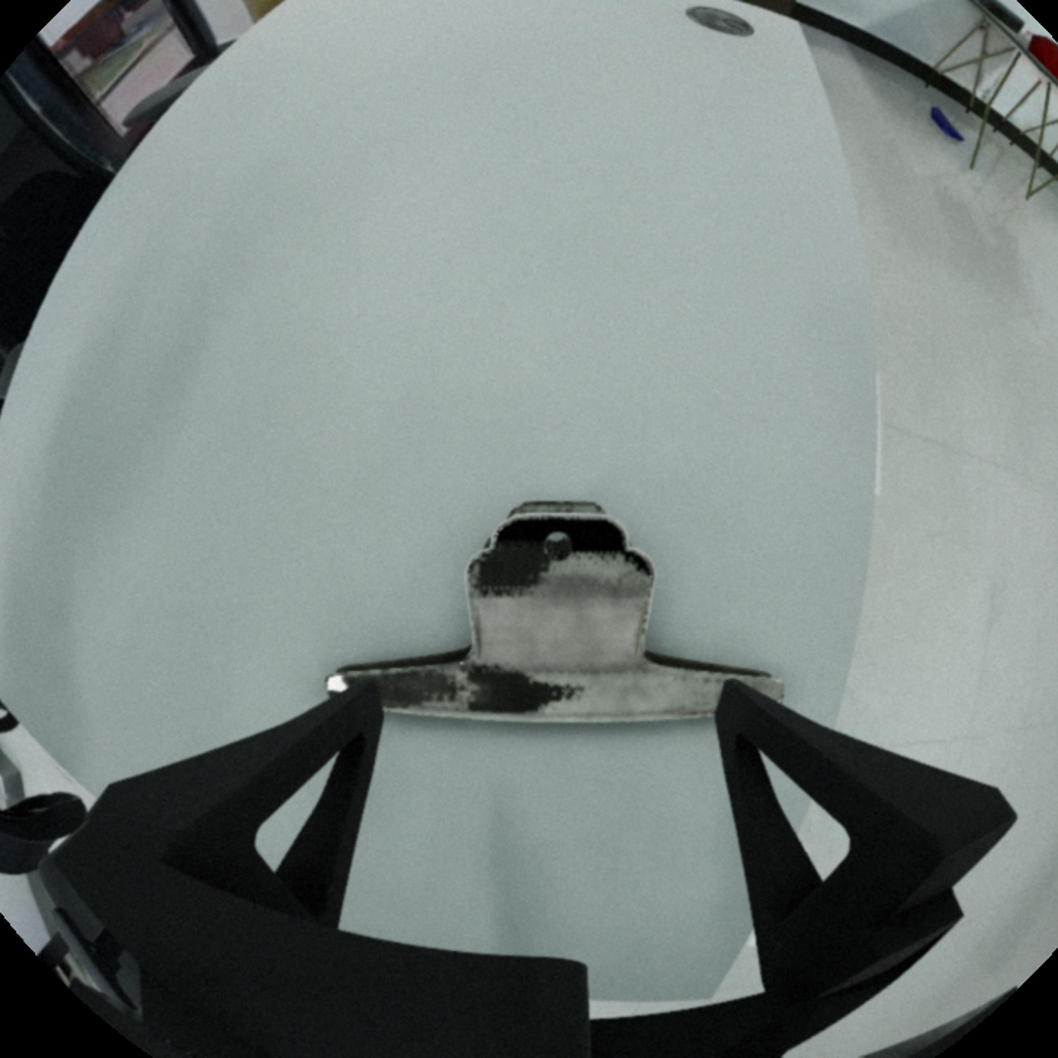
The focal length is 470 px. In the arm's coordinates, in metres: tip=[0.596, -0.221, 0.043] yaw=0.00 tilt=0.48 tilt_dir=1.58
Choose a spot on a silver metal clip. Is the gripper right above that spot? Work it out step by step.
Silver metal clip: at (576, 657)
Going straight down, the gripper lands at: (548, 671)
Error right in the picture ≈ 0.009 m
Error up in the picture ≈ 0.006 m
Picture right, in the arm's axes = (cos(yaw), sin(yaw)) = (cos(0.00), sin(0.00)) = (1.000, 0.000)
Picture up, in the arm's axes = (-sin(yaw), cos(yaw)) = (0.000, 1.000)
Move = error right × picture right + error up × picture up = 0.009 × (1.000, 0.000) + 0.006 × (0.000, 1.000) = (0.009, 0.006) m
Target = tip + move = (0.596, -0.221) + (0.009, 0.006) = (0.605, -0.215) m
Distance to move = √(0.009² + 0.006²) = 0.011 m
Lined up (within 0.02 m)? 0.011 < 0.02, so yes
